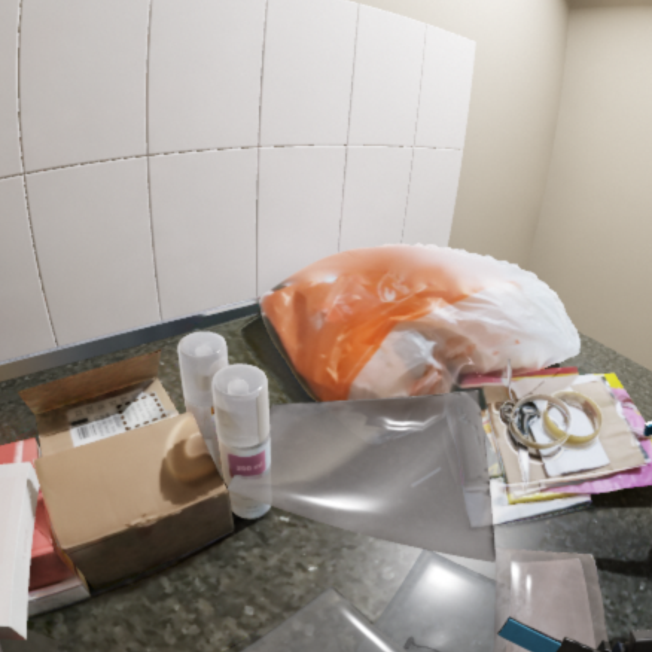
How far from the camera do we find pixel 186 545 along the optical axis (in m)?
0.386

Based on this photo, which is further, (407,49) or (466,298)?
(407,49)

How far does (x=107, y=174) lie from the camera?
55.6 cm

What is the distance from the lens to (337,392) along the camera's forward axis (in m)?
0.581

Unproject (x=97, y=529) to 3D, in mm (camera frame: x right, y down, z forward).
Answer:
(-203, 184, 308)

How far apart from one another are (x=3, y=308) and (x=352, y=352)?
0.563 meters

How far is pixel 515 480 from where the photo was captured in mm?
482

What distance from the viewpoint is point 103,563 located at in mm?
320

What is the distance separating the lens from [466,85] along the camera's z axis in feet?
2.964

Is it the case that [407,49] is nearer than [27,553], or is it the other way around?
[27,553]

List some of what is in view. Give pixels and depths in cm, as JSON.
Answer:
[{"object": "brown cardboard box", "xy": [98, 448], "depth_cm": 34.7}, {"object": "brown paper envelope", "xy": [622, 442], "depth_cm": 50.2}, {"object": "large empty clear plastic bag", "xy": [410, 453], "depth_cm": 47.9}]

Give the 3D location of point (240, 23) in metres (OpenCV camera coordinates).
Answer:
(-0.142, -0.491, 0.550)

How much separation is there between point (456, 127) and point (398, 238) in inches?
13.09

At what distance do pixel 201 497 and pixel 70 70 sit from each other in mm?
584

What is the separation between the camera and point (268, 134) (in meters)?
0.685

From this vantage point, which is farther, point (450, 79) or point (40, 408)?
point (450, 79)

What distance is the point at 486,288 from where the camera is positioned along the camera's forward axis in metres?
0.598

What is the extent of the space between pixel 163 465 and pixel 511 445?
44.2cm
